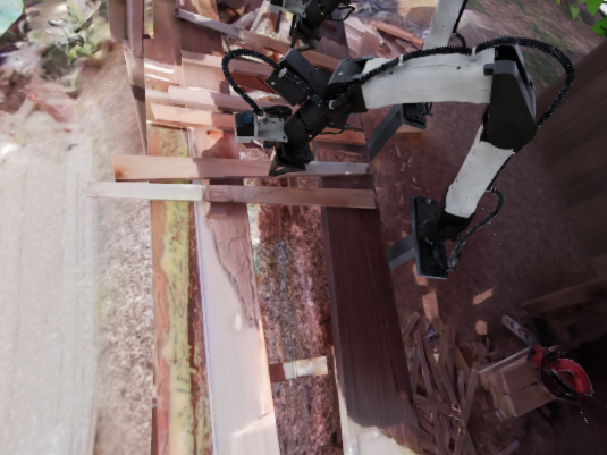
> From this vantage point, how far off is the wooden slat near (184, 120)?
0.744 m
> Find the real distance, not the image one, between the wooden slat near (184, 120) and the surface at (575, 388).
1.774 m
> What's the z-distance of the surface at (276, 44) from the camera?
0.931 m
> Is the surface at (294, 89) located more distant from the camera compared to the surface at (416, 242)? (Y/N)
N
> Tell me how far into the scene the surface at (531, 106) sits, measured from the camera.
0.410 m
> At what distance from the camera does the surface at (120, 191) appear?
0.647 m
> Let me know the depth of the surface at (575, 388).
1.268 m
